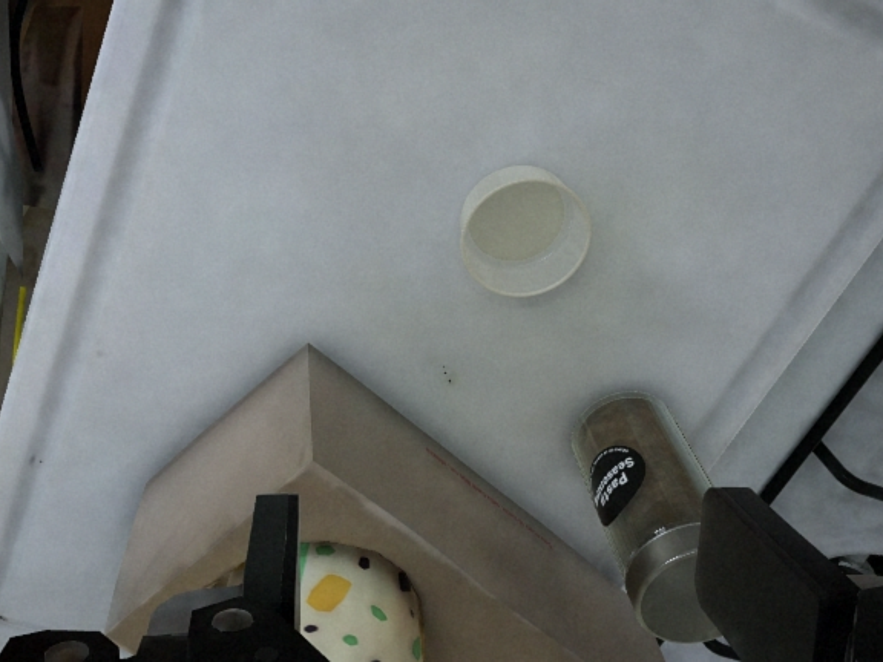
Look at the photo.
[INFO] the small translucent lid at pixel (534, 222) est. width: 0.046 m
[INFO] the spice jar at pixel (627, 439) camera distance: 0.365 m
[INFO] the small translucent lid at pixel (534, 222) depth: 0.353 m
